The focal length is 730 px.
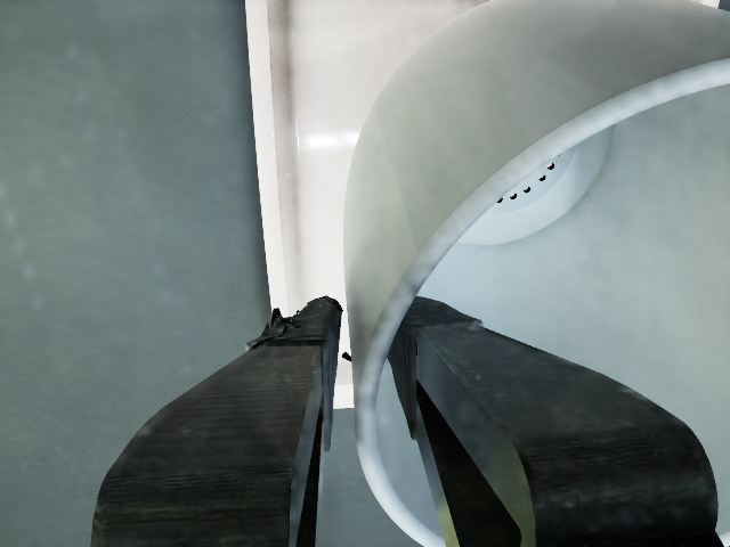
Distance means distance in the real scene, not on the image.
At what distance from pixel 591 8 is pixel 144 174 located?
158mm

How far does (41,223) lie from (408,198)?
0.169m

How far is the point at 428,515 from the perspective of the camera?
154 mm

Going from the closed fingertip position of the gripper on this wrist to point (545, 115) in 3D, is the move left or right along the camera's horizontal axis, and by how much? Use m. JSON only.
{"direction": "right", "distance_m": 0.027}

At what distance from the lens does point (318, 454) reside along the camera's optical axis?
0.396 feet

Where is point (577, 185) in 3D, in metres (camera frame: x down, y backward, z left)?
(-0.029, -0.236, -0.069)

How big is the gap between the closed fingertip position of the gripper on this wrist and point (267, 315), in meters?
0.140

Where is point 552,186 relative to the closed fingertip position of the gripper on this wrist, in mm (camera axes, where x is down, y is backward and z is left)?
(-35, -82, -61)

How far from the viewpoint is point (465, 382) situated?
95mm

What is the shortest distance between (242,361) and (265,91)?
13.2 cm

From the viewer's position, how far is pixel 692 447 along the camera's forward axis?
7.6cm

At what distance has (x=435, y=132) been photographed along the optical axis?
0.132 m

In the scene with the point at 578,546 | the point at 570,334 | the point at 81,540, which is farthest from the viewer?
the point at 81,540

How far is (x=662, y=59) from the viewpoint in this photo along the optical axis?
0.107m

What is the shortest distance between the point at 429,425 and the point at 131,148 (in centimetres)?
15.8

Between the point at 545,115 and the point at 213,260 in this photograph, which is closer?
the point at 545,115

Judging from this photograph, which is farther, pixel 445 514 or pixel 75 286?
pixel 75 286

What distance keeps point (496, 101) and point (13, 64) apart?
161mm

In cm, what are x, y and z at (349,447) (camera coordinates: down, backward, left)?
(8.1, -34.1, 0.7)

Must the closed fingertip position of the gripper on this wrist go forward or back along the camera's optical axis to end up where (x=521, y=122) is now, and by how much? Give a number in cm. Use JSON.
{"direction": "back", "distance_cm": 4.1}

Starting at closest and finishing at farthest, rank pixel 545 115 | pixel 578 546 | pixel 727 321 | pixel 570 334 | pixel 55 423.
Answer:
1. pixel 578 546
2. pixel 545 115
3. pixel 727 321
4. pixel 570 334
5. pixel 55 423

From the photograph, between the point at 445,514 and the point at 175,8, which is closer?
the point at 445,514

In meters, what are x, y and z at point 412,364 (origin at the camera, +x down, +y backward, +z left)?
(0.015, -0.125, -0.008)

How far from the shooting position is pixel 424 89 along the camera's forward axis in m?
0.148

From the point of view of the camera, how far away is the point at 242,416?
89mm

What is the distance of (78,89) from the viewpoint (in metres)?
0.224

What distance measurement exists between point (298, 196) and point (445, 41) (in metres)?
0.108
